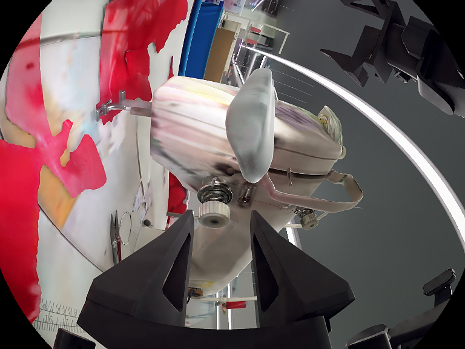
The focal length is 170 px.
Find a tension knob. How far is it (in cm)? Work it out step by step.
Position in the image: (208, 214)
Opposite edges: (198, 214), (229, 214)
Size in pixels = 229 − 198 = 31 px
Actual size ≈ 2.0 cm
Distance = focal length × actual size / size in pixels = 170 × 2.0 / 31 = 11.0 cm
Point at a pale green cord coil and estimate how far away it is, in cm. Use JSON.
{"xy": [331, 122], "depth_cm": 12.5}
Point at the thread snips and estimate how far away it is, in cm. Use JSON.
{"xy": [113, 243], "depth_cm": 17.5}
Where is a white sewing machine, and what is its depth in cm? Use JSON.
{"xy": [241, 153], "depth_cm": 4.8}
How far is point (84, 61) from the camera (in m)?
0.072
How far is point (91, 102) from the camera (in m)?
0.100
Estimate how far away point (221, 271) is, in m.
0.258
